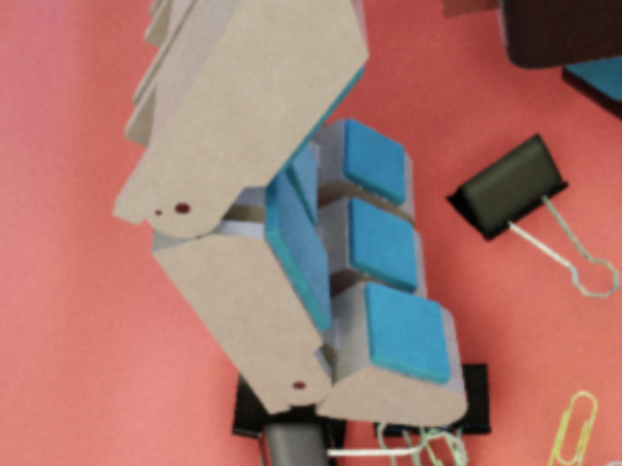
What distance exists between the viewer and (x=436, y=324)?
0.248 metres

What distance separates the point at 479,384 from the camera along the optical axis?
29.2cm

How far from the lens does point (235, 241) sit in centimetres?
20.4

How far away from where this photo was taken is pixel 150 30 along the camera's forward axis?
0.773ft

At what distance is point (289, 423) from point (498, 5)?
14.5 cm

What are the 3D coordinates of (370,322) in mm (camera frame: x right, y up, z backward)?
(12, -19, -240)

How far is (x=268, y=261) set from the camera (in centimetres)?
20.8

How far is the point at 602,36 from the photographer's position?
6.53 inches

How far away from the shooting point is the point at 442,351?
243mm

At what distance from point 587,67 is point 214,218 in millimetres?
146

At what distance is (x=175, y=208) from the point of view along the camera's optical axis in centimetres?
19.8

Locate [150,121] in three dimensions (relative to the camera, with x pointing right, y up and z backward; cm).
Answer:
(-3.1, 2.2, -21.1)

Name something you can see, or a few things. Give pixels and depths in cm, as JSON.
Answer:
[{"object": "large black binder clip", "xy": [533, 177], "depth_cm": 32.7}]

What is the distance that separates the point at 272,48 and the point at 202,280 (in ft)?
0.183
